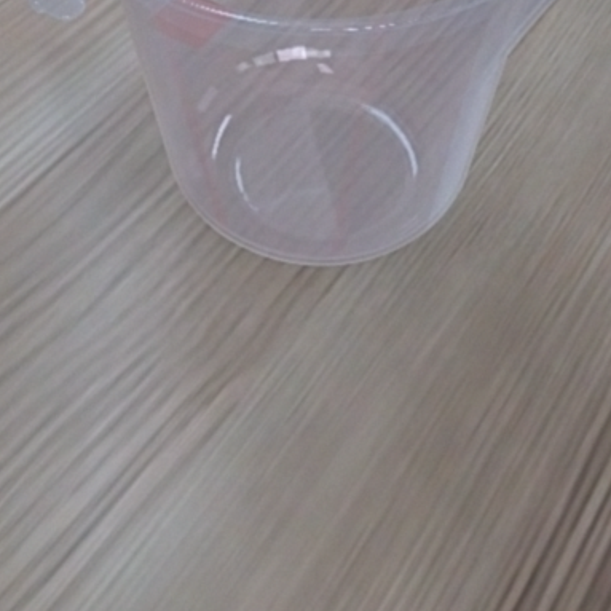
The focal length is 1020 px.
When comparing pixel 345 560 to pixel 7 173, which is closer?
pixel 345 560

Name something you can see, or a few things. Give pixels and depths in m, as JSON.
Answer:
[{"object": "empty clear measuring cup", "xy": [318, 5], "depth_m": 0.266}]

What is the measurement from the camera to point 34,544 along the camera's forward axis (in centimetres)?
20.9

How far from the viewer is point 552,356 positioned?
0.24m

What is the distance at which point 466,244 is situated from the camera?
0.832 ft

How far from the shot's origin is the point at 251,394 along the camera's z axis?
229 mm

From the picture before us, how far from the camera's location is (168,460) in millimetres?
220

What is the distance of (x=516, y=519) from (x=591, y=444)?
0.03 m

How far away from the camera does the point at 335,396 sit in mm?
230

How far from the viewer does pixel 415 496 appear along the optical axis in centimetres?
21.7

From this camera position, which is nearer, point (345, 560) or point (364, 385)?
point (345, 560)

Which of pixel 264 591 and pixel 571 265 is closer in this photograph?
pixel 264 591

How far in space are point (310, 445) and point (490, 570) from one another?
44mm

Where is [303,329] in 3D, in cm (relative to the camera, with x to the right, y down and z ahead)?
(0.0, 0.5, 23.9)

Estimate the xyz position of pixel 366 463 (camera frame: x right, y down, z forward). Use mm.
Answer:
(13, 33, 221)

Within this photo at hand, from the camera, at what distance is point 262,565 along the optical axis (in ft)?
0.68

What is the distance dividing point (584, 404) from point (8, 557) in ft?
0.41

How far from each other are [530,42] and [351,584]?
167 millimetres
